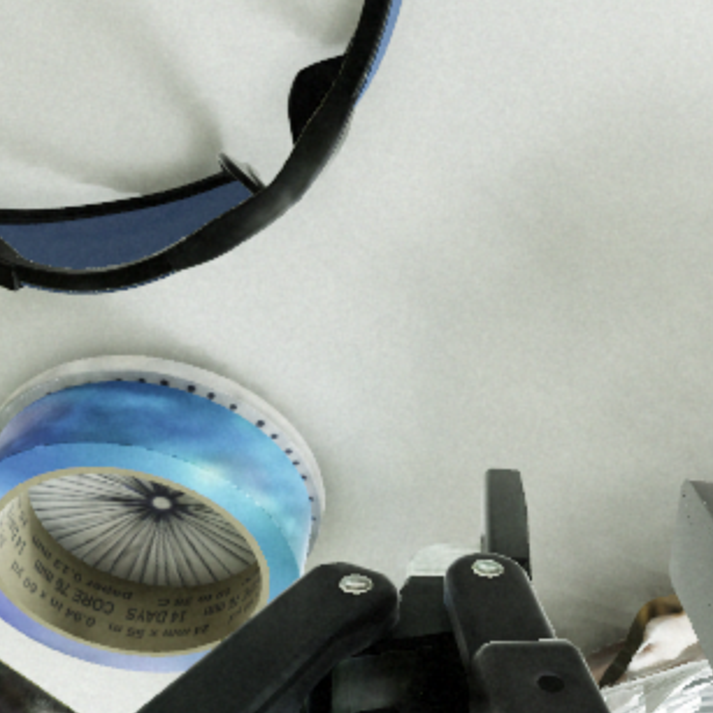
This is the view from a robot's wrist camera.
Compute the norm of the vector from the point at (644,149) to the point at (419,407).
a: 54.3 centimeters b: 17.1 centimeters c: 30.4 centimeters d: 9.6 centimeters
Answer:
d: 9.6 centimeters
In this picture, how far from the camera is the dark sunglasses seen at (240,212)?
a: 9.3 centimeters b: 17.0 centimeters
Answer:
b: 17.0 centimeters
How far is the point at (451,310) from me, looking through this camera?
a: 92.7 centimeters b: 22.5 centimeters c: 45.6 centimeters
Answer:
b: 22.5 centimeters
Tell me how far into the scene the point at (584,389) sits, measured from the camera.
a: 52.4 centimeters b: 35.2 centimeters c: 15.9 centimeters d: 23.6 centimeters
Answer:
d: 23.6 centimeters
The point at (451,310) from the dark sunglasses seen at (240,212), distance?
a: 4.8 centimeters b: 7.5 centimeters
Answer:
b: 7.5 centimeters
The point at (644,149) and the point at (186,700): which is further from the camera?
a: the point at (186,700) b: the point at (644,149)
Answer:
b: the point at (644,149)
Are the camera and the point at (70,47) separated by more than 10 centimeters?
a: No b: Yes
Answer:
b: Yes
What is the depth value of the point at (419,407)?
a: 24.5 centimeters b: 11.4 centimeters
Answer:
a: 24.5 centimeters
